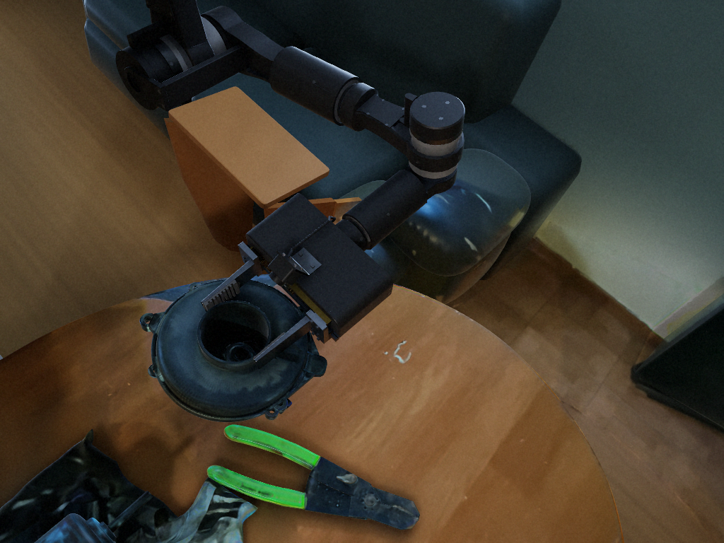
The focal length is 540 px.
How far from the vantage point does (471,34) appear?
149.4cm

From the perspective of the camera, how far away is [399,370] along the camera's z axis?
2.193 ft

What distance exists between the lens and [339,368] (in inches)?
25.67

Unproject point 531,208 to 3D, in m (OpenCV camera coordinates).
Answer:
(0.505, -0.189, 1.608)

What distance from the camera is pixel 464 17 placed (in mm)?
1484

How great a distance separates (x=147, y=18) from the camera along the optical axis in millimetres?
1846

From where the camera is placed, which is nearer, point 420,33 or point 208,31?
point 208,31

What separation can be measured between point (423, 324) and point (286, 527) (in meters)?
0.300

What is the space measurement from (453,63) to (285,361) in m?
1.305

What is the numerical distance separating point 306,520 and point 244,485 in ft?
0.236

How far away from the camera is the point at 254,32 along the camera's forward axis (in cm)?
68.6

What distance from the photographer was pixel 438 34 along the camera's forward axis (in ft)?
5.152

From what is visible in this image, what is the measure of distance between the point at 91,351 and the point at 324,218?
0.989 ft

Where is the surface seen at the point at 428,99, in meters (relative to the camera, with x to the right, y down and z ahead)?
(0.069, -0.178, 0.559)

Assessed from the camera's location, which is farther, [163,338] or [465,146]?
[465,146]

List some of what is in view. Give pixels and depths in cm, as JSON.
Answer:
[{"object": "grey motor", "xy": [88, 531], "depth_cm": 43.4}, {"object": "green handled wire stripper", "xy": [347, 496], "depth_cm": 56.1}]

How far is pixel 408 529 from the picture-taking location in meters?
0.554

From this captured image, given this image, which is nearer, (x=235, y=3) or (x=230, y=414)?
(x=230, y=414)
